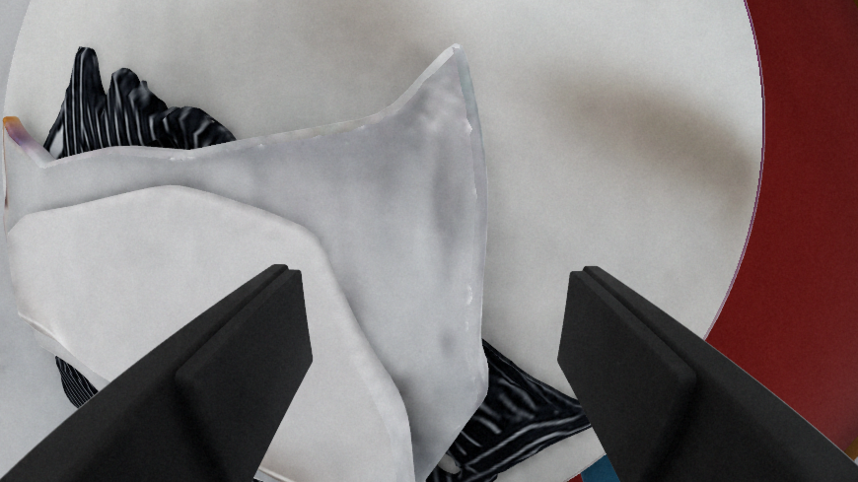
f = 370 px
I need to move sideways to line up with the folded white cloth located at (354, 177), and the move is 3 centimetres left.
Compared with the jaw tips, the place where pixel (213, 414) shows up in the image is lower.
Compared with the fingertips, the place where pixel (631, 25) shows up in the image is higher.
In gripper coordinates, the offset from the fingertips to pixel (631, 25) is 11 centimetres right, 11 centimetres up and 11 centimetres forward.
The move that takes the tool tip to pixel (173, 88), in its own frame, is 18 centimetres left, 9 centimetres up and 14 centimetres forward.
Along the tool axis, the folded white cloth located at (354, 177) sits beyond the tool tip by 6 centimetres.
